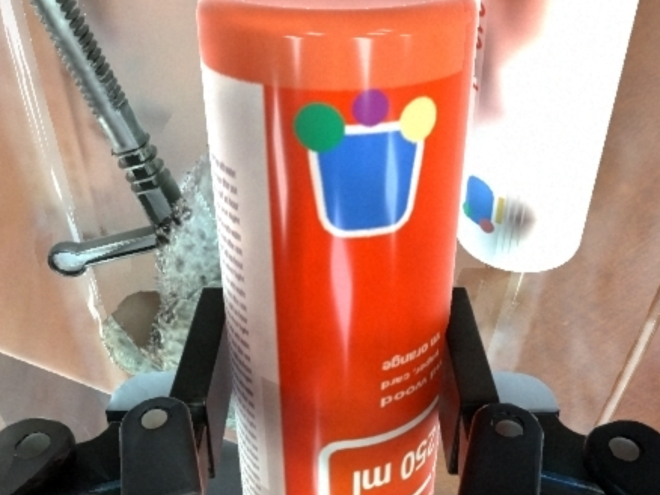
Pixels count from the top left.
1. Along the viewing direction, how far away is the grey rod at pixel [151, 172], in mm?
254 mm
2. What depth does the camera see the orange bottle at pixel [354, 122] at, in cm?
10.1 cm
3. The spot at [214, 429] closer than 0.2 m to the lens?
Yes
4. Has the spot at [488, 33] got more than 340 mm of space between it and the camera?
No
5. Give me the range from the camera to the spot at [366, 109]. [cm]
10.0 cm
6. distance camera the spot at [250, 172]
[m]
0.110 m
